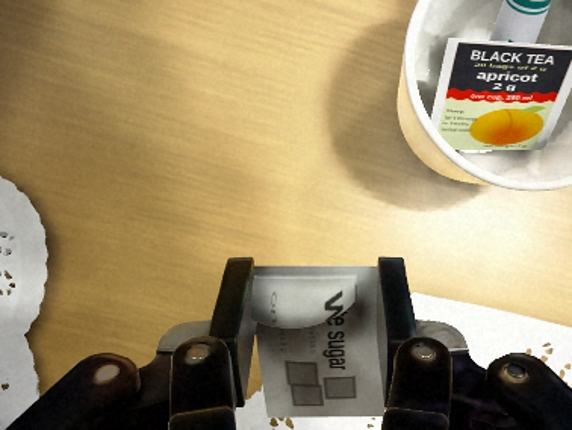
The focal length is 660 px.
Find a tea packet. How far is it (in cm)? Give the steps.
Position in the image: (528, 105)
Opposite edges: (435, 92), (565, 101)
Apparent size = √((565 − 435)² + (101 − 92)²) = 130 px
Actual size ≈ 5.5 cm
Distance = focal length × actual size / apparent size = 660 × 5.5 / 130 = 27.9 cm
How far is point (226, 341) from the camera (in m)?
0.151
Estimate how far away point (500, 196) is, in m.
0.331
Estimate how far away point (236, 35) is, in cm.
32.7
